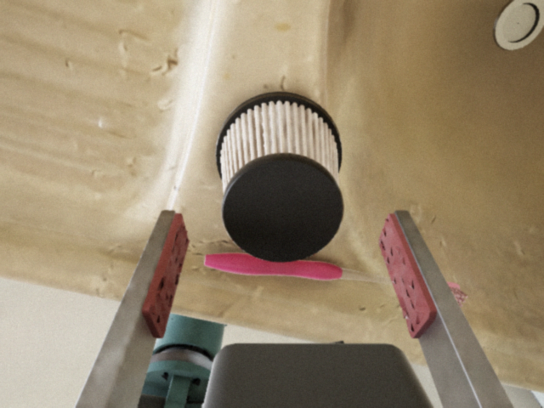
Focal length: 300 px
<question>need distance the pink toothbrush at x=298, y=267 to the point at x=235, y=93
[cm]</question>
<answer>11.3</answer>
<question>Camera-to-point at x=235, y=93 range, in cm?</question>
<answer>15.5</answer>
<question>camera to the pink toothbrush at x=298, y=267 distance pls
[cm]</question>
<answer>19.8</answer>
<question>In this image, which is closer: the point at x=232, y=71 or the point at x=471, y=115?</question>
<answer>point at x=232, y=71</answer>
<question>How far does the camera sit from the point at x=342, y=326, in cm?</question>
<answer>23.5</answer>
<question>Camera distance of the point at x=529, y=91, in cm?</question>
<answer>34.5</answer>
